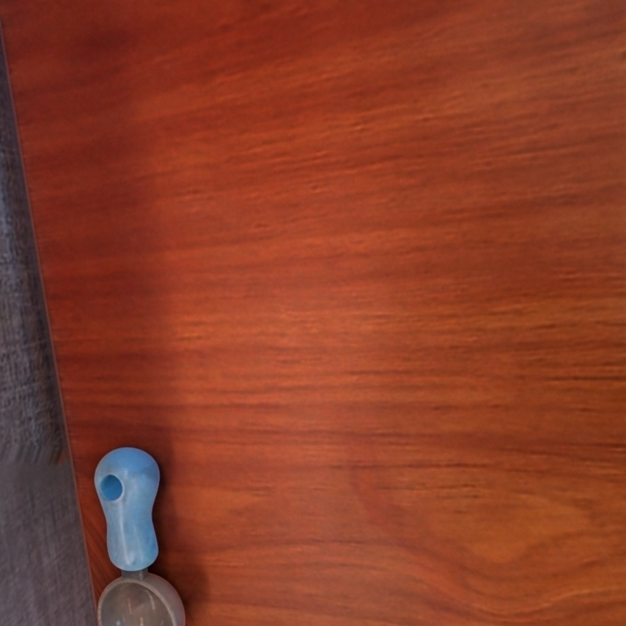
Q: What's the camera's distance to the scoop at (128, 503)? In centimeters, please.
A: 20 centimeters
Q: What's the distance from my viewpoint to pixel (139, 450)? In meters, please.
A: 0.20 meters
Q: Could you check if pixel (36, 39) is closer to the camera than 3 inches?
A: no
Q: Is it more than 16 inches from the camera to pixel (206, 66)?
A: no
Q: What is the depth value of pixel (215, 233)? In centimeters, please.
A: 19 centimeters
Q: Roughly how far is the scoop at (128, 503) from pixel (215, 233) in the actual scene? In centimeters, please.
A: 10 centimeters
